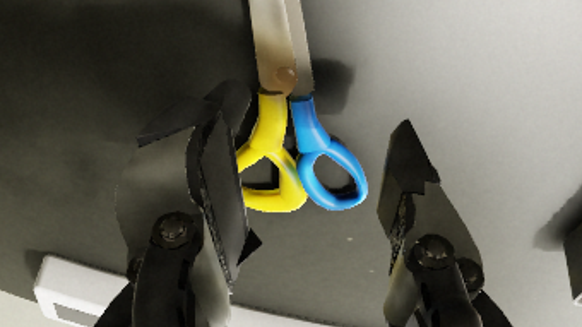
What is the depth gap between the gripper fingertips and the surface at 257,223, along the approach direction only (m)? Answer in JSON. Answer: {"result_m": 0.023}
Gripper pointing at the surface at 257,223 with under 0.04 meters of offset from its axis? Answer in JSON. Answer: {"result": false}
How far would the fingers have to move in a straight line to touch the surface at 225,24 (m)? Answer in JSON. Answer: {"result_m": 0.048}
